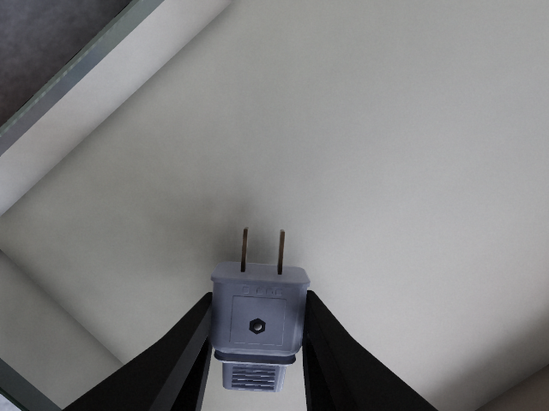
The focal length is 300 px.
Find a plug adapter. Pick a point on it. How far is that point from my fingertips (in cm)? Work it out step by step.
Where the fingertips would meet: at (259, 303), depth ≈ 11.2 cm
Plug adapter: at (268, 300), depth ≈ 9.7 cm
Ahead = object depth - fingertip depth = 9.7 - 11.2 = -1.5 cm
Right of the fingertips ≈ 0.3 cm
Down from the fingertips ≈ -0.6 cm
Distance = sqrt(ahead^2 + right^2 + down^2) = sqrt((-1.5)^2 + 0.3^2 + (-0.6)^2) = 1.6 cm
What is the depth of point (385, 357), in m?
0.140
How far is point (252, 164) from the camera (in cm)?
11.9
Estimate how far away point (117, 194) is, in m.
0.121
